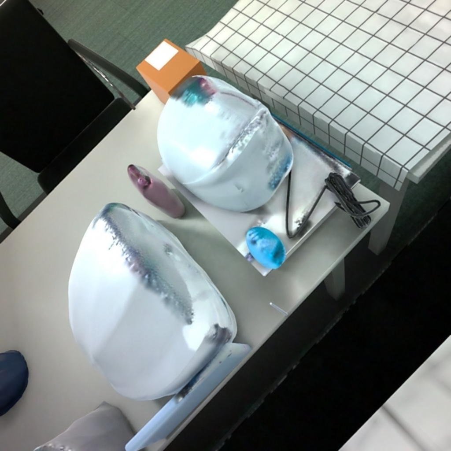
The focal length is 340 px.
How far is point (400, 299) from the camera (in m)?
1.168
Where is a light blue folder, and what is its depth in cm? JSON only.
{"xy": [223, 357], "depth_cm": 45.3}
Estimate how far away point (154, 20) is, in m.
2.149
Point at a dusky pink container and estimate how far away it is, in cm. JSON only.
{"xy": [149, 186], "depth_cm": 55.0}
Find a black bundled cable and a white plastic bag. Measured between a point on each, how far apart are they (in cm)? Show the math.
Black bundled cable: at (360, 212), depth: about 48.8 cm
White plastic bag: at (220, 160), depth: about 48.4 cm
Difference in the image plane: about 21.7 cm
Depth difference = 48.8 - 48.4 = 0.4 cm
Distance = sqrt(difference in the image plane^2 + depth difference^2) = sqrt(21.7^2 + 0.4^2) = 21.7 cm
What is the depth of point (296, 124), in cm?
154.4
